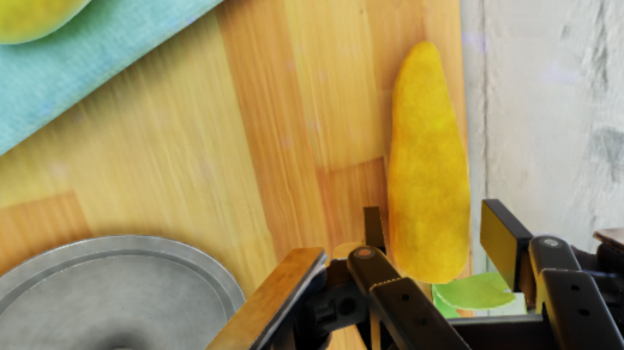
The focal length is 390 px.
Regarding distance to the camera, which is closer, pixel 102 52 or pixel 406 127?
pixel 102 52

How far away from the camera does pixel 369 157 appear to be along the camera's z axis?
0.581ft

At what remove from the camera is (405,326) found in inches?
3.35

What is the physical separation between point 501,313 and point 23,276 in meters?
0.22

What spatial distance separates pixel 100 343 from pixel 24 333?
0.02 meters

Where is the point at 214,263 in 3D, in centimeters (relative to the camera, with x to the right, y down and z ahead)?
(-3.8, 3.5, 16.0)

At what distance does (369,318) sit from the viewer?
0.12 meters

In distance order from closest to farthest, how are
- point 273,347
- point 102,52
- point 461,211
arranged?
point 273,347, point 102,52, point 461,211

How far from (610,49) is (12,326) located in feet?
0.73

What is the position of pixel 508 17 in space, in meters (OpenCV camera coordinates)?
(0.082, -0.066, 0.151)

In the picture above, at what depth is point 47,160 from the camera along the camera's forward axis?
0.13m

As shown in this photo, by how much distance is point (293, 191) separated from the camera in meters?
0.17

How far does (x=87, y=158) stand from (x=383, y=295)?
0.354 ft

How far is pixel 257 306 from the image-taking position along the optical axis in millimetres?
99

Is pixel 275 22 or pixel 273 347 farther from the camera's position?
pixel 275 22

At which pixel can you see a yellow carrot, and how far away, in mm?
[431, 155], 157 mm

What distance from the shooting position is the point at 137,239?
0.483 ft

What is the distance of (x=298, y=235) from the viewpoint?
0.17m
